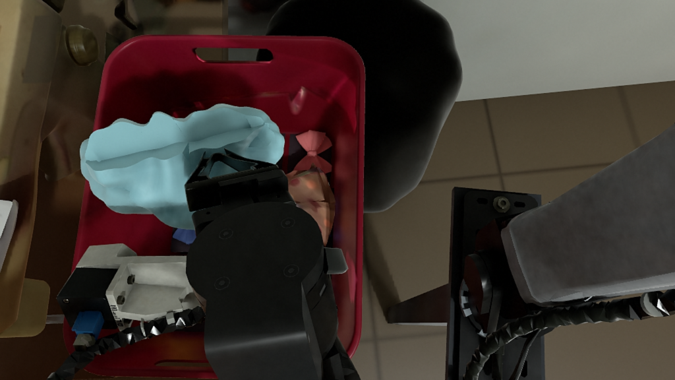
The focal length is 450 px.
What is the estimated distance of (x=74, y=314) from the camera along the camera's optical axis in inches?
10.77

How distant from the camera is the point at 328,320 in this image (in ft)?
0.659

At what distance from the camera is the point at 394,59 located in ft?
2.384

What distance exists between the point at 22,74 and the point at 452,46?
24.58 inches

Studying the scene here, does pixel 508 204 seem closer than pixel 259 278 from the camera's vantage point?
No

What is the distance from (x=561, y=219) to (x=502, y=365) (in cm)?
22.1

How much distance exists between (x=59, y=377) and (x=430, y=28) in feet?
2.280

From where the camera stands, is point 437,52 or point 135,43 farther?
point 437,52

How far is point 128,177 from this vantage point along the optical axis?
33.0 centimetres

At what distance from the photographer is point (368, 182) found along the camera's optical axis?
1.018 meters

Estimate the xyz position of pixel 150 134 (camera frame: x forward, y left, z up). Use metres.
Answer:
(0.356, 0.146, 0.043)

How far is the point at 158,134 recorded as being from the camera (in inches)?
14.09

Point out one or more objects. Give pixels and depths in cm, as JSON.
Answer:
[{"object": "olive-brown knob", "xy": [78, 44], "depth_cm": 55.8}]

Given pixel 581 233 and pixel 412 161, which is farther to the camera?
pixel 412 161

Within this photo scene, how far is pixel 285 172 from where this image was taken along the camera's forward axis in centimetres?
65.3

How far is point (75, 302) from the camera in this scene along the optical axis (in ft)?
0.877

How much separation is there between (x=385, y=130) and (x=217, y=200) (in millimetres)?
532

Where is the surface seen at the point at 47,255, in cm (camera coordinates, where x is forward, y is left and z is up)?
(61.7, 39.4, -8.9)
